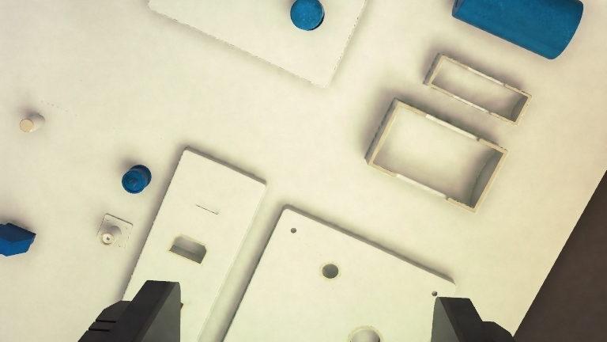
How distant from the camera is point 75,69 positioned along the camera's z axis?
15.64 inches

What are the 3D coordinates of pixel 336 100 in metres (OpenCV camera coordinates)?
(0.019, -0.040, 0.396)

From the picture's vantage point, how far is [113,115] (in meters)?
0.402

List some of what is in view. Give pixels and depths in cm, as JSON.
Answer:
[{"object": "small blue block", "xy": [20, 239], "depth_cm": 40.0}, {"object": "blue short cylinder", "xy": [314, 11], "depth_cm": 33.9}, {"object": "small blue peg", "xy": [133, 180], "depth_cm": 39.2}]

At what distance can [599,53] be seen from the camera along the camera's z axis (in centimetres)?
38.6

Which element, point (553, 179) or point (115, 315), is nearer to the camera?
point (115, 315)

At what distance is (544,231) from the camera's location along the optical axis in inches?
16.09

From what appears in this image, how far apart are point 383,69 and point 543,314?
0.179m

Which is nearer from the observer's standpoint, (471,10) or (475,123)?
(471,10)

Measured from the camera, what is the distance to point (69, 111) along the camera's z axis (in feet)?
1.321

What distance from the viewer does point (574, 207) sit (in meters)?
0.405

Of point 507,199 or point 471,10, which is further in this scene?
point 507,199

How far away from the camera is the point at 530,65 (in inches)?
15.31

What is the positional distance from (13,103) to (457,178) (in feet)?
0.845

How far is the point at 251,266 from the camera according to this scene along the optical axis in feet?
1.374

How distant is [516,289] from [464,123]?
105mm

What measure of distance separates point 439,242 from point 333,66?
12.2 cm

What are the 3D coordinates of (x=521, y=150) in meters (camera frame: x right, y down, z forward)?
(0.124, -0.011, 0.399)
